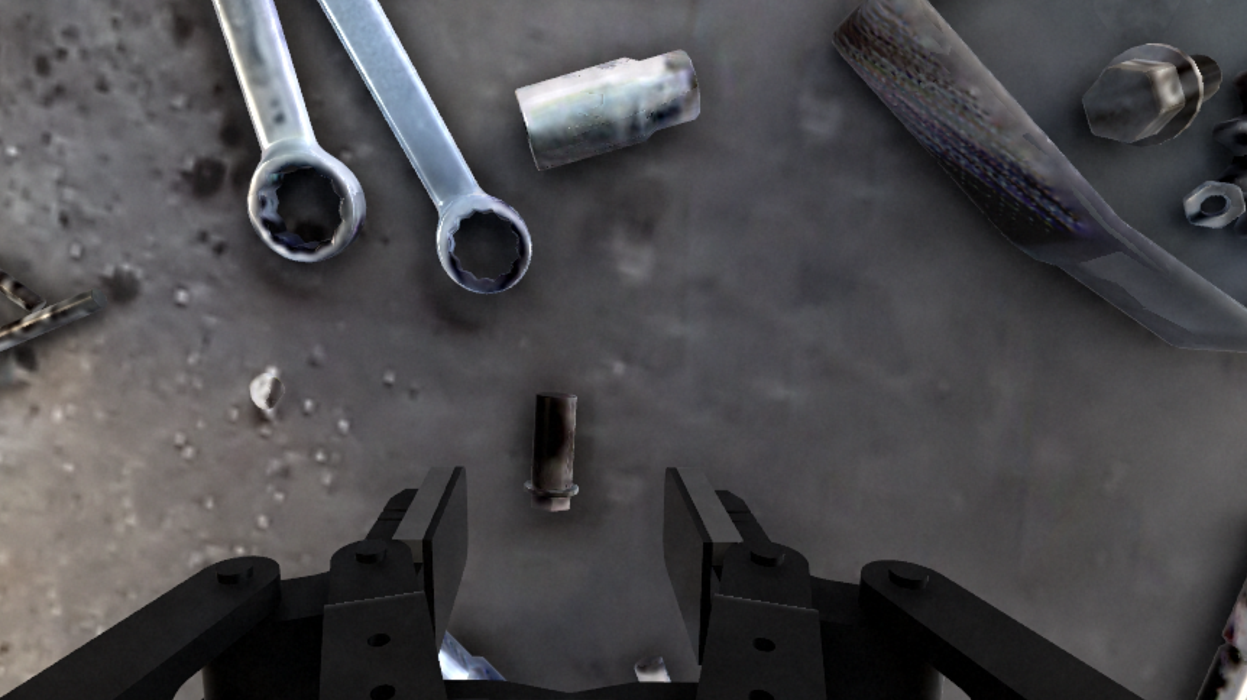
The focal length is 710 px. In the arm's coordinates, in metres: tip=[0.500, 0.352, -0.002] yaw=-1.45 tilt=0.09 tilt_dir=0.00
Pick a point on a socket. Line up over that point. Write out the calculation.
Socket: at (550, 119)
Going straight down, the gripper lands at: (563, 468)
Error right in the image ≈ -0.003 m
Error up in the image ≈ 0.087 m
Image right, in the arm's axes = (cos(yaw), sin(yaw)) = (cos(-1.45), sin(-1.45)) = (0.121, -0.993)
Image up, in the arm's axes = (-sin(yaw), cos(yaw)) = (0.993, 0.121)
Move = error right · image right + error up · image up = -0.003 · (0.121, -0.993) + 0.087 · (0.993, 0.121) = (0.086, 0.014) m
Goal = tip + move = (0.500, 0.352) + (0.086, 0.014) = (0.586, 0.366) m
Distance to move = √(0.086² + 0.014²) = 0.087 m
Lined up already (within 0.02 m)? 0.087 ≥ 0.02, so no
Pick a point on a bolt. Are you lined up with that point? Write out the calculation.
Bolt: at (560, 430)
Going straight down, the gripper lands at: (563, 468)
Error right in the image ≈ 0.000 m
Error up in the image ≈ 0.010 m
Image right, in the arm's axes = (cos(yaw), sin(yaw)) = (cos(-1.45), sin(-1.45)) = (0.121, -0.993)
Image up, in the arm's axes = (-sin(yaw), cos(yaw)) = (0.993, 0.121)
Move = error right · image right + error up · image up = 0.000 · (0.121, -0.993) + 0.010 · (0.993, 0.121) = (0.010, 0.001) m
Goal = tip + move = (0.500, 0.352) + (0.010, 0.001) = (0.510, 0.353) m
Distance to move = √(0.010² + 0.001²) = 0.010 m
Lined up (within 0.02 m)? 0.010 < 0.02, so yes
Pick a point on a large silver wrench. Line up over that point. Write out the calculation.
Large silver wrench: at (355, 5)
Going straight down, the gripper lands at: (563, 468)
Error right in the image ≈ -0.051 m
Error up in the image ≈ 0.119 m
Image right, in the arm's axes = (cos(yaw), sin(yaw)) = (cos(-1.45), sin(-1.45)) = (0.121, -0.993)
Image up, in the arm's axes = (-sin(yaw), cos(yaw)) = (0.993, 0.121)
Move = error right · image right + error up · image up = -0.051 · (0.121, -0.993) + 0.119 · (0.993, 0.121) = (0.112, 0.065) m
Goal = tip + move = (0.500, 0.352) + (0.112, 0.065) = (0.612, 0.417) m
Distance to move = √(0.112² + 0.065²) = 0.129 m
Lined up already (within 0.02 m)? 0.129 ≥ 0.02, so no
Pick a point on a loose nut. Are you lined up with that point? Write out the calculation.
Loose nut: at (1233, 201)
Going straight down, the gripper lands at: (563, 468)
Error right in the image ≈ 0.162 m
Error up in the image ≈ 0.067 m
Image right, in the arm's axes = (cos(yaw), sin(yaw)) = (cos(-1.45), sin(-1.45)) = (0.121, -0.993)
Image up, in the arm's axes = (-sin(yaw), cos(yaw)) = (0.993, 0.121)
Move = error right · image right + error up · image up = 0.162 · (0.121, -0.993) + 0.067 · (0.993, 0.121) = (0.086, -0.153) m
Goal = tip + move = (0.500, 0.352) + (0.086, -0.153) = (0.586, 0.199) m
Distance to move = √(0.086² + (-0.153)²) = 0.176 m
Lined up (within 0.02 m)? 0.176 ≥ 0.02, so no
